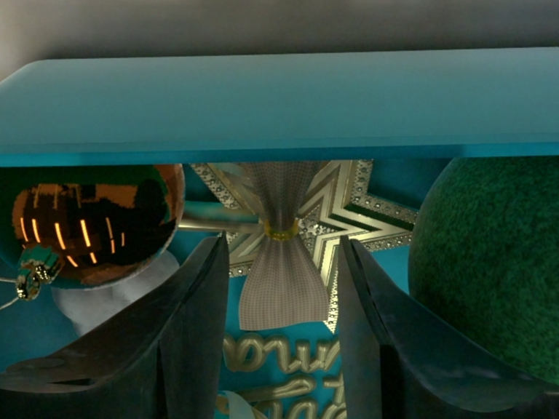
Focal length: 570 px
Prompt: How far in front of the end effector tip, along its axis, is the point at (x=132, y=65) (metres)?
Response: 0.020 metres

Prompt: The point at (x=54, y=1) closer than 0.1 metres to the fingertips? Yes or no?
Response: yes

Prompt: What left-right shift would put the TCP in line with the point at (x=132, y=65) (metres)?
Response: left: 0.034 metres

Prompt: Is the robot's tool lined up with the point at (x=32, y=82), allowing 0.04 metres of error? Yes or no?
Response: no

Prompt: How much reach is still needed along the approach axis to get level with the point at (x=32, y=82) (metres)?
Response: 0.010 metres

